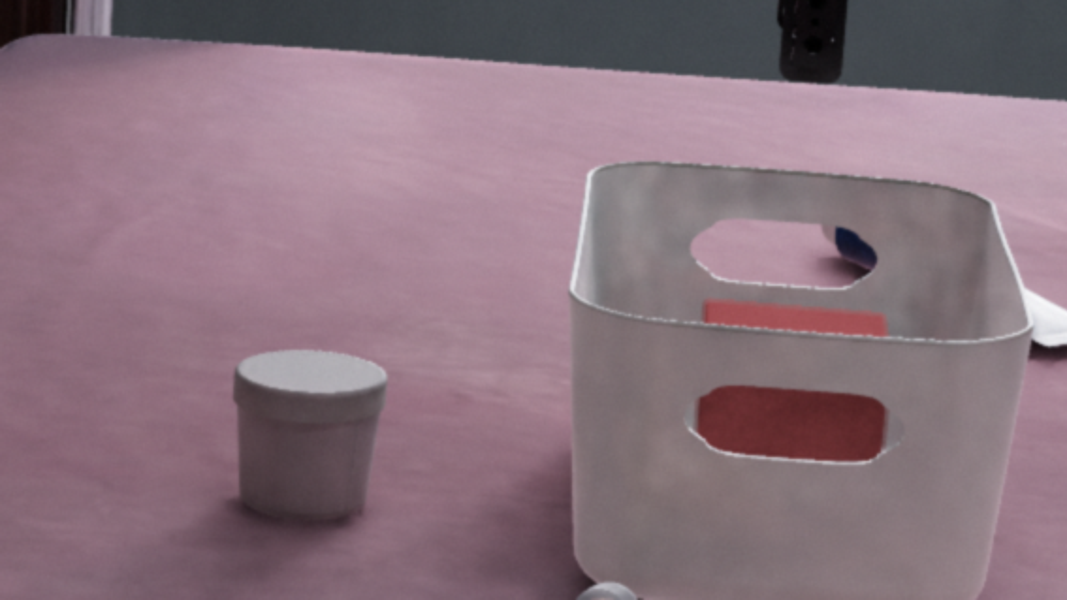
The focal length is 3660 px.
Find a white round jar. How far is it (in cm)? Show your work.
Location: (296, 452)
Endpoints: (239, 461), (370, 468)
Apparent size = √((370 - 239)² + (468 - 461)²) = 131 px
Real size ≈ 4.8 cm
Distance from the camera = focal length × real size / apparent size = 3660 × 4.8 / 131 = 134.1 cm
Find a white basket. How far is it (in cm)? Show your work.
Location: (830, 521)
Endpoints: (570, 380), (1023, 380)
Apparent size = 1023 - 570 = 453 px
Real size ≈ 15.6 cm
Distance from the camera = focal length × real size / apparent size = 3660 × 15.6 / 453 = 126.0 cm
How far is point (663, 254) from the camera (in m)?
1.475
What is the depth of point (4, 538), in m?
1.299
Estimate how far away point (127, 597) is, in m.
1.251
